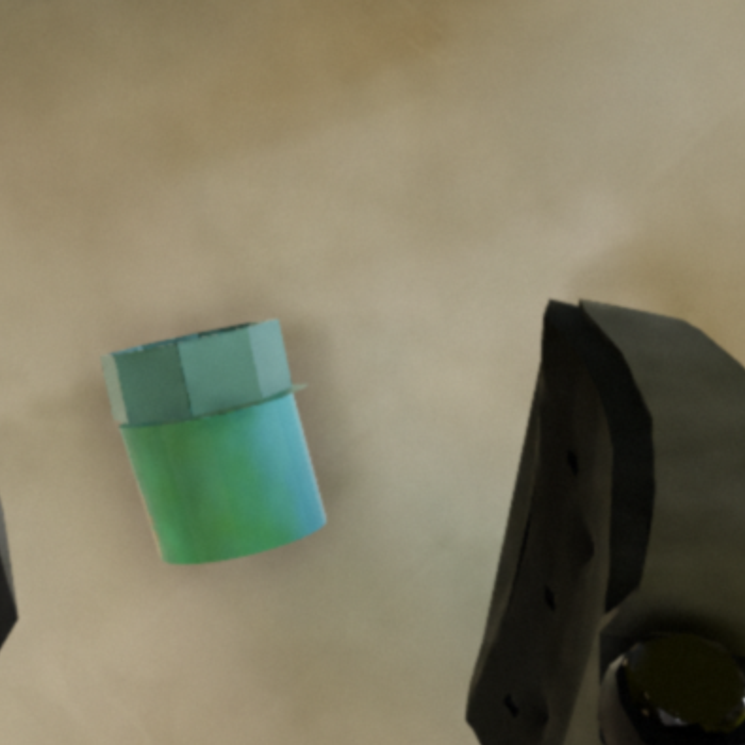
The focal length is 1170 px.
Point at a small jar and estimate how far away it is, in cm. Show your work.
Position in the image: (234, 495)
Endpoints: (194, 334), (244, 556)
Apparent span = sqrt((244 - 194)**2 + (556 - 334)**2) = 228 px
Physical span ~ 3.3 cm
Distance = focal length * physical span / apparent span = 1170 * 3.3 / 228 = 16.9 cm
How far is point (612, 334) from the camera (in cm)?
9.2
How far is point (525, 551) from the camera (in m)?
0.112
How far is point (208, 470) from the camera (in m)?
0.169
